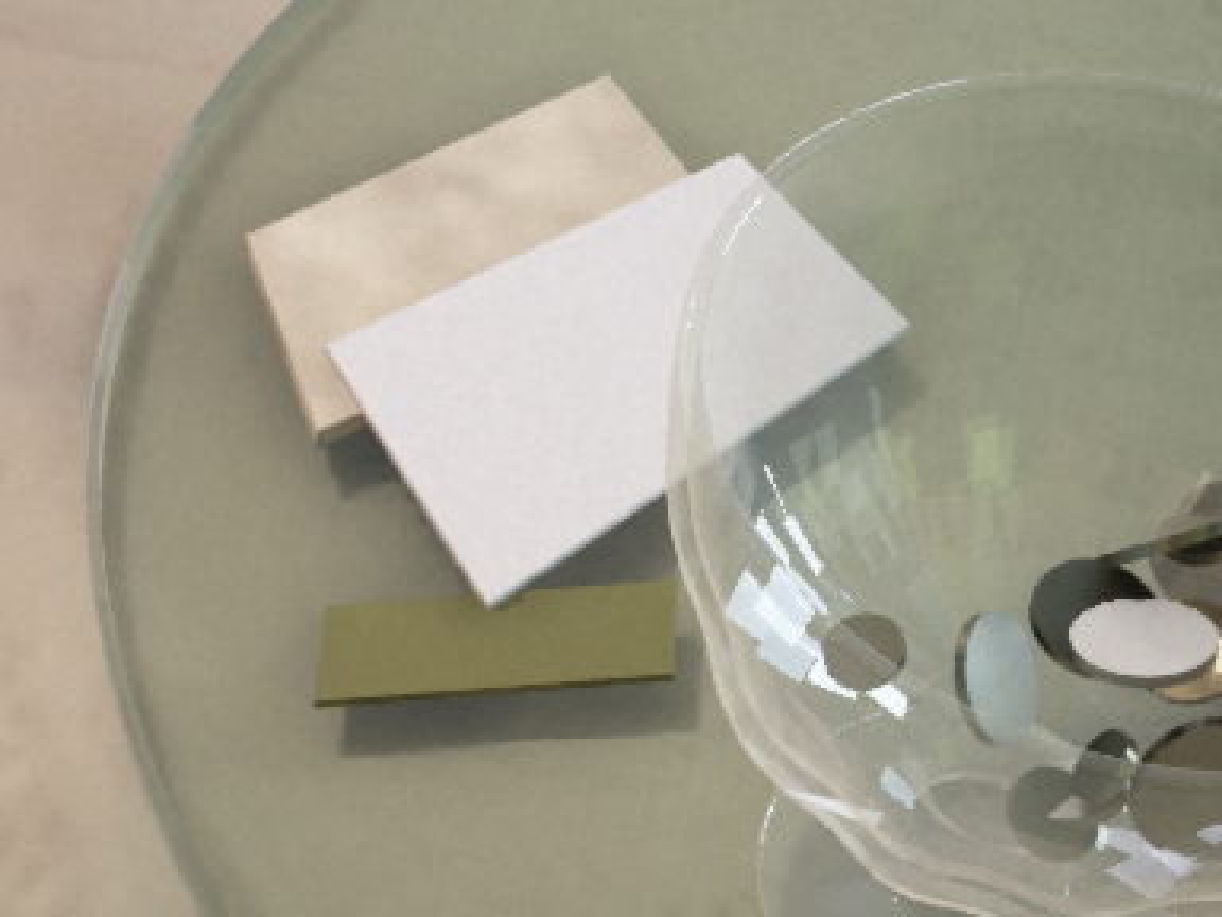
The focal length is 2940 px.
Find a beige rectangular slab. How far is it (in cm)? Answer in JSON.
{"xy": [561, 144], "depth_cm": 45.9}
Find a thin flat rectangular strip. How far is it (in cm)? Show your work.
Pixel: (599, 638)
Edges: (318, 656), (674, 631)
Apparent size = √((674 − 318)² + (656 − 631)²) = 357 px
Physical size ≈ 4.9 cm
Depth = focal length × physical size / apparent size = 2940 × 4.9 / 357 = 40.4 cm
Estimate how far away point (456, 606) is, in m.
0.40
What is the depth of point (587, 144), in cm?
45.9
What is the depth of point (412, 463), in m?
0.41
